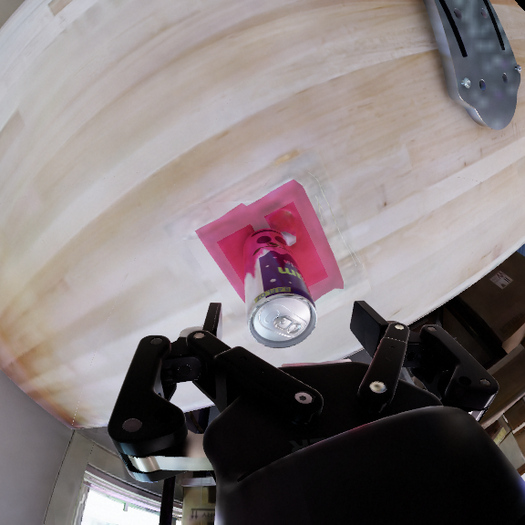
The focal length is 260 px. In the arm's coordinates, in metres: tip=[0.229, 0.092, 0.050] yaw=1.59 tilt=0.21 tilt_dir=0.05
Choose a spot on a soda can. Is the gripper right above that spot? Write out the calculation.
Soda can: pixel (277, 309)
Spot straight below the gripper: (285, 302)
Offset right in the picture ≈ -0.005 m
Offset up in the picture ≈ -0.005 m
Picture right, in the arm's axes = (cos(yaw), sin(yaw)) = (cos(1.59), sin(1.59)) = (-0.019, 1.000)
Picture up, in the arm's axes = (-sin(yaw), cos(yaw)) = (-1.000, -0.019)
Move = offset right * picture right + offset up * picture up = -0.005 * (-0.019, 1.000) + (-0.005) * (-1.000, -0.019) = (0.005, -0.005) m
Goal = tip + move = (0.229, 0.092) + (0.005, -0.005) = (0.234, 0.087) m
Distance to move = sqrt(0.005^2 + (-0.005)^2) = 0.007 m
Lined up (within 0.02 m)? 0.007 < 0.02, so yes
